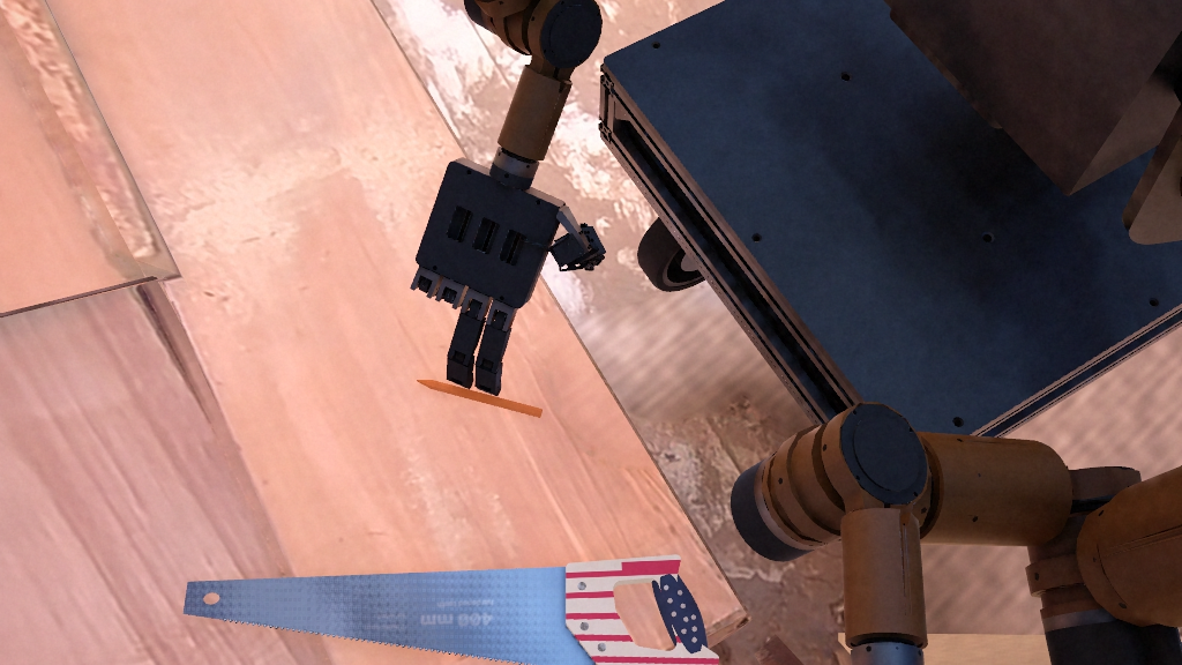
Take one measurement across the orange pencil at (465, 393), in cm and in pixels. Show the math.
Physical size ≈ 14.9 cm
Opposite edges: (416, 380), (541, 413)
Apparent size = √((541 − 416)² + (413 − 380)²) = 129 px
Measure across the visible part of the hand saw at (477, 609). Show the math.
Physical size ≈ 53.8 cm
Opposite edges: (183, 609), (699, 609)
Apparent size = 699 − 183 = 516 px
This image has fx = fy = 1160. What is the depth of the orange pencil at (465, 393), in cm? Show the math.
Distance from the camera = focal length × physical size / apparent size = 1160 × 14.9 / 129 = 134.0 cm
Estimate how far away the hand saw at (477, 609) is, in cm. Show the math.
Distance from the camera = focal length × physical size / apparent size = 1160 × 53.8 / 516 = 120.9 cm
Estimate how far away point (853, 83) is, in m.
1.213
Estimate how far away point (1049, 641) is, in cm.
92.0
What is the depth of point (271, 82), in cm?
153.1
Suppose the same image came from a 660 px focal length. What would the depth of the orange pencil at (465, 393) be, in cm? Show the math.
Distance from the camera = focal length × physical size / apparent size = 660 × 14.9 / 129 = 76.2 cm
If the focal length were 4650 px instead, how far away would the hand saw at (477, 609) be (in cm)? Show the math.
Distance from the camera = focal length × physical size / apparent size = 4650 × 53.8 / 516 = 484.8 cm
